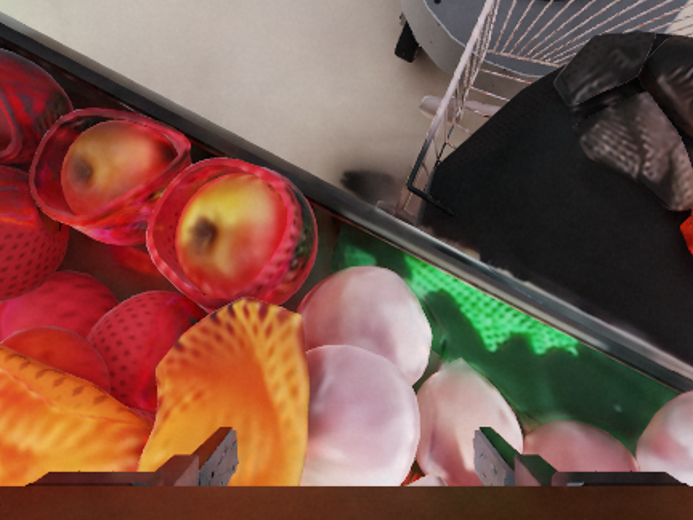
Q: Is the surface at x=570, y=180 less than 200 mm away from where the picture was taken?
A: nope
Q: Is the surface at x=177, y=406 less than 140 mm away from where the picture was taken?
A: nope
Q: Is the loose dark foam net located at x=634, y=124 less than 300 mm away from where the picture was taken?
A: nope
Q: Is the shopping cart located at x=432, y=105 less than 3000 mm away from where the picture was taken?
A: yep
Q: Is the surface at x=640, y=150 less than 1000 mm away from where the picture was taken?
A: yep
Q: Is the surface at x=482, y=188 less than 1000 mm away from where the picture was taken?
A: yep
